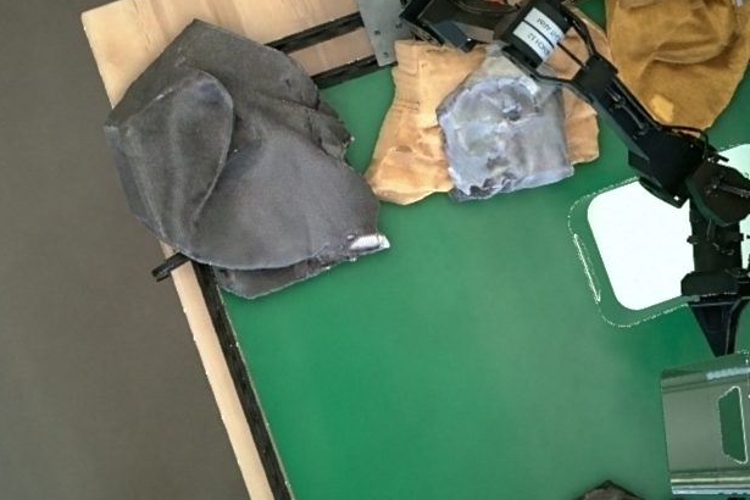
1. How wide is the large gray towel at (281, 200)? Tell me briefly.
I'd say 0.9 ft.
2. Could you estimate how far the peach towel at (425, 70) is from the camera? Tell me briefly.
14.6 ft, roughly.
